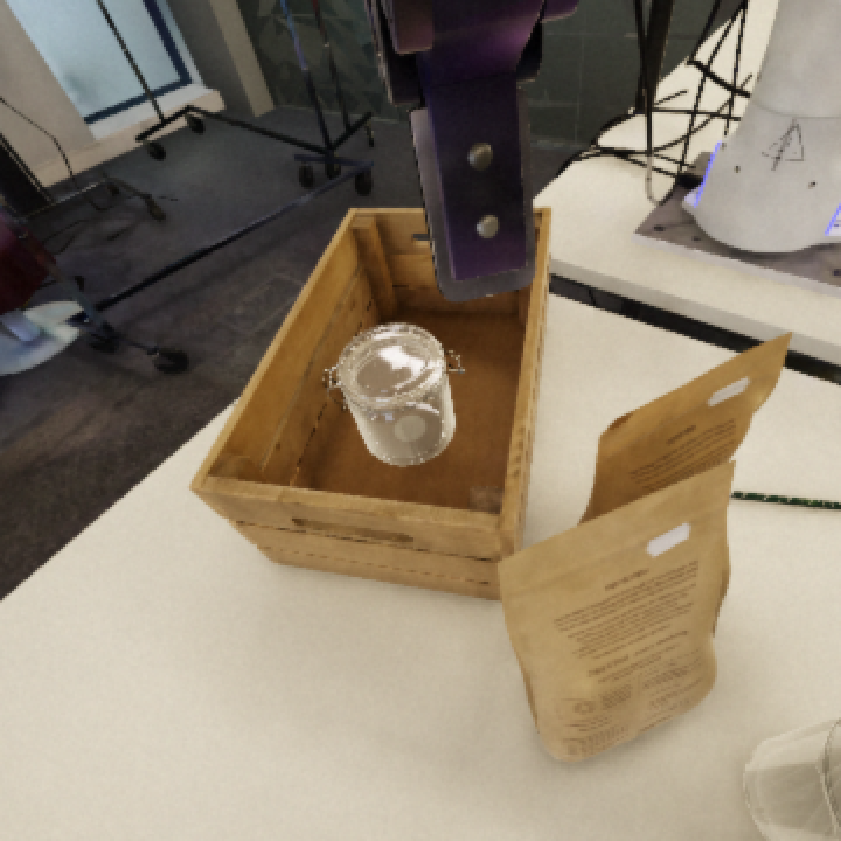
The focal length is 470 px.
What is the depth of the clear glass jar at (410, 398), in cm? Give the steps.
Actual span ≈ 13.1 cm
Endpoints: (352, 341), (450, 438)
Apparent span = √((450 - 352)² + (438 - 341)²) = 138 px
Depth = focal length × actual span / apparent span = 470 × 13.1 / 138 = 44.6 cm
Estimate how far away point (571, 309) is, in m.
0.586
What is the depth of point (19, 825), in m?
0.328
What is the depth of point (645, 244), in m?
0.615
